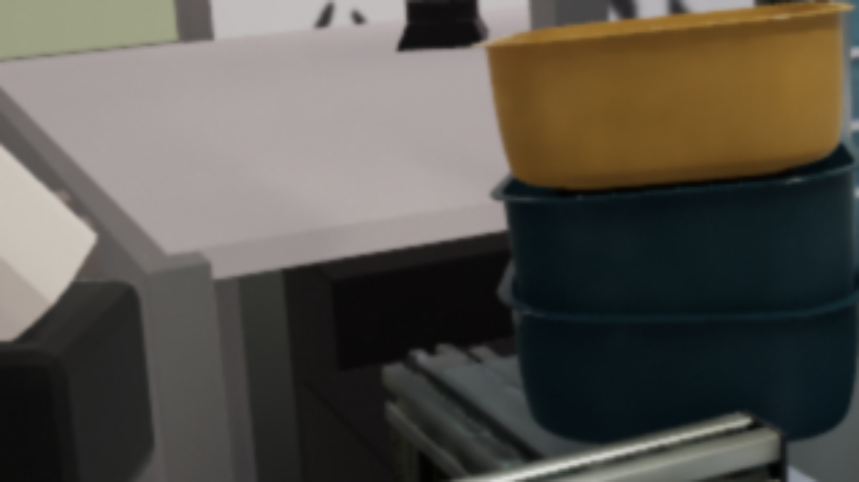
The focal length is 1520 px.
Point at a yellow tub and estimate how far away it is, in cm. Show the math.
Location: (659, 82)
Opposite edges: (496, 116), (842, 82)
Size in pixels = √((842 - 496)² + (116 - 82)²) = 348 px
Actual size ≈ 14.5 cm
Depth = focal length · actual size / size in pixels = 1520 · 14.5 / 348 = 63.3 cm
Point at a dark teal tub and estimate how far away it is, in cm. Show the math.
Location: (602, 239)
Opposite edges: (512, 258), (856, 216)
Size in pixels = √((856 - 512)² + (258 - 216)²) = 347 px
Actual size ≈ 14.6 cm
Depth = focal length · actual size / size in pixels = 1520 · 14.6 / 347 = 64.0 cm
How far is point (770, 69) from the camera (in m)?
0.611
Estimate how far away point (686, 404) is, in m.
0.637
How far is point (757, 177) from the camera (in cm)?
63.8
